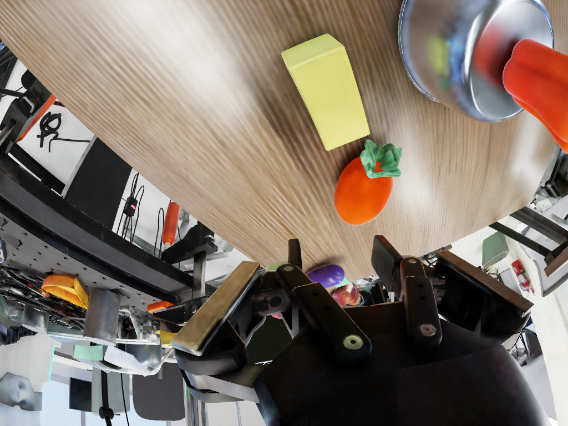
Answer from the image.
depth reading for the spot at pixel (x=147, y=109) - 14.1 centimeters
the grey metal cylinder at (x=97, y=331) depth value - 21.7 centimeters
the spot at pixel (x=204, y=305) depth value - 8.7 centimeters
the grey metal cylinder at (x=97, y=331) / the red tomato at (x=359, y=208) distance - 29.9 centimeters
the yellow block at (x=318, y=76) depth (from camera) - 11.3 centimeters
